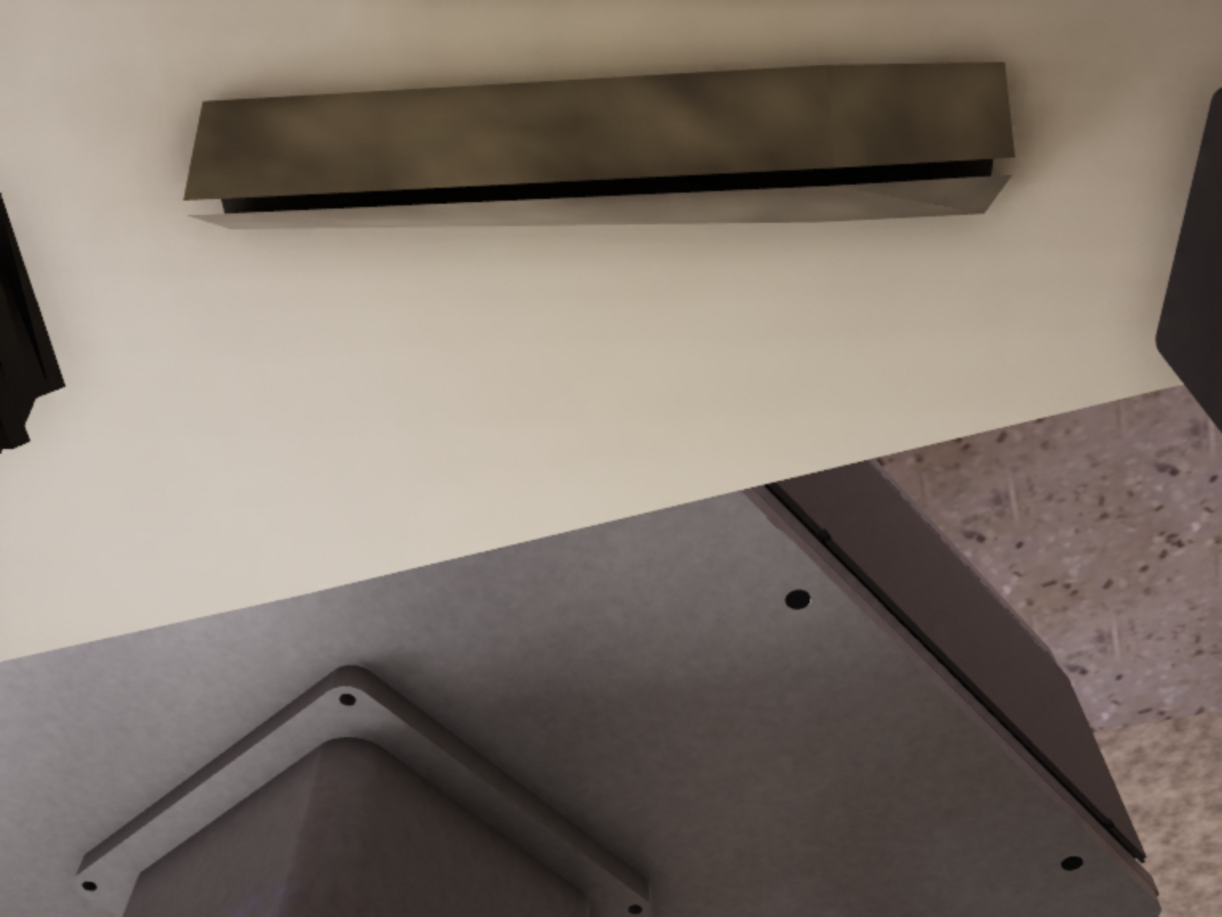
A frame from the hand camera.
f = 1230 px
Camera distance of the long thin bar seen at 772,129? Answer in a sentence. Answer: In camera coordinates, the long thin bar seen at 772,129 has a depth of 0.096 meters.
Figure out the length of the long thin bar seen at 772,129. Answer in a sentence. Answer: Tip to tip, the long thin bar seen at 772,129 measures about 0.064 meters.
